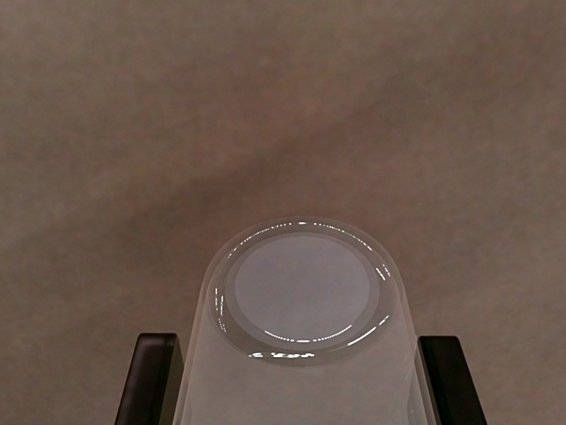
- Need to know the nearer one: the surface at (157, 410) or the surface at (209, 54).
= surface at (157, 410)
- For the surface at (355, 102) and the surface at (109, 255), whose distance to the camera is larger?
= surface at (109, 255)
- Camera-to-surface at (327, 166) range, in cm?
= 18.5
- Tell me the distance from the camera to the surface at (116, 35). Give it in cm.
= 16.2
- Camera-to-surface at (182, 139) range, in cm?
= 17.9
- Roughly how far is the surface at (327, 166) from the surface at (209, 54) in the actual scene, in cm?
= 4.9
